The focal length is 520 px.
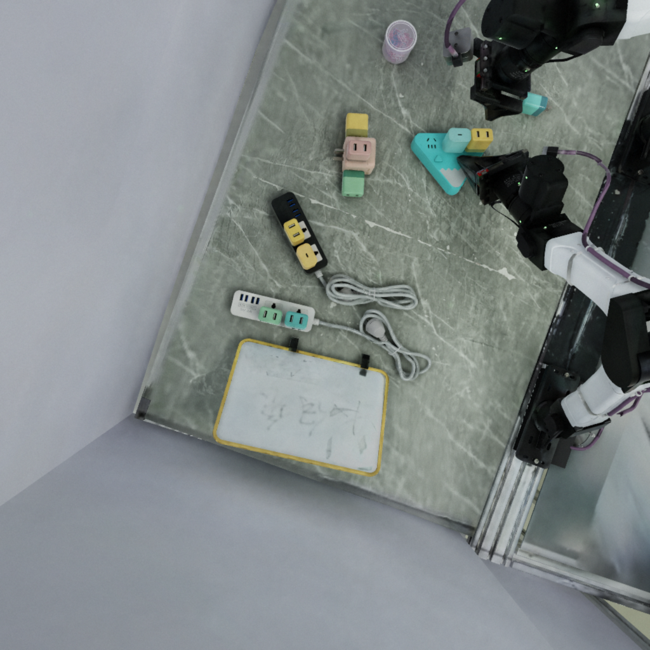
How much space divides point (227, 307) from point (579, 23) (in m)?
0.719

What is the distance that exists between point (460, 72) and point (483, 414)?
69.2 centimetres

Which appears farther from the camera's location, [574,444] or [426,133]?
[574,444]

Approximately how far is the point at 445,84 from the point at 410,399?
0.638 metres

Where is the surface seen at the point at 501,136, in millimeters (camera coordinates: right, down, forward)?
(357, -382, 1059)

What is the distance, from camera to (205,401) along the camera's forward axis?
1.022m

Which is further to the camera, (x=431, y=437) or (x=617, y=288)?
(x=431, y=437)

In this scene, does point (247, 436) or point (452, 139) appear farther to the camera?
point (452, 139)

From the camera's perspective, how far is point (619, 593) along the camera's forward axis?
109.9cm

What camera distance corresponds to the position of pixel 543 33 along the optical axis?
73.3 cm

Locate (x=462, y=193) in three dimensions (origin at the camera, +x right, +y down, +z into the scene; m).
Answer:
(0.277, -0.266, 1.055)

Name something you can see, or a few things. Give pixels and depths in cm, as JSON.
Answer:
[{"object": "yellow plug", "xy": [482, 143], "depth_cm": 98.4}, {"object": "whiteboard", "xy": [279, 395], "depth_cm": 95.2}, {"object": "light teal plug", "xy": [461, 139], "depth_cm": 97.4}]

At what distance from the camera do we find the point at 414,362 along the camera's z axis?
1042 mm

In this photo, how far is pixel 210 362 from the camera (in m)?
1.022

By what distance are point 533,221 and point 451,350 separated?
0.307 meters

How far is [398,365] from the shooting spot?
102.0 centimetres

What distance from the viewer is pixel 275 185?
1.028 meters

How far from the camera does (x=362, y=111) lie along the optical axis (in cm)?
103.9
